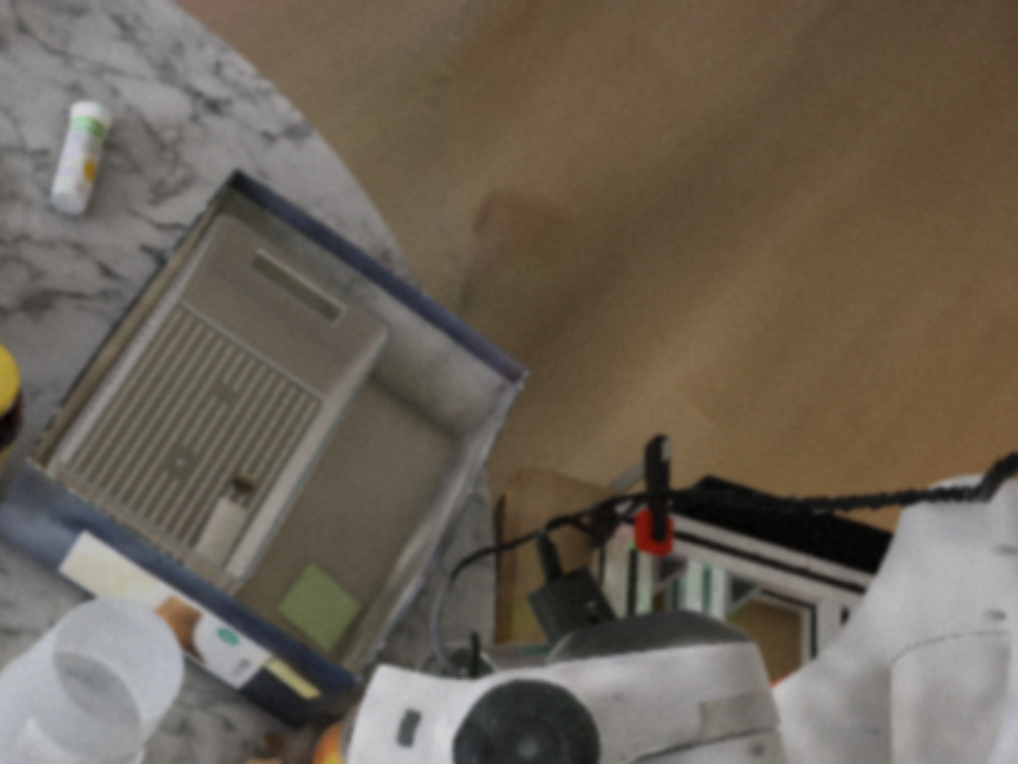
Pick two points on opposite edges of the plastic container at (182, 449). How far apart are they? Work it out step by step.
Actual size ≈ 15.3 cm
Edge pixels: (131, 339), (315, 464)
Size in pixels = √((315 − 131)² + (464 − 339)²) = 222 px
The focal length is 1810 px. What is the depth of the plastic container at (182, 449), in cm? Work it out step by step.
Depth = focal length × actual size ÷ size in pixels = 1810 × 15.3 ÷ 222 = 124.7 cm
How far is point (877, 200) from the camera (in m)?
2.85
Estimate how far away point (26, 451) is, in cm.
132.0
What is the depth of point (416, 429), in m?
1.45
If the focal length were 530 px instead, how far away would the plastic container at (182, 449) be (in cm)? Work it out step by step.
Depth = focal length × actual size ÷ size in pixels = 530 × 15.3 ÷ 222 = 36.5 cm
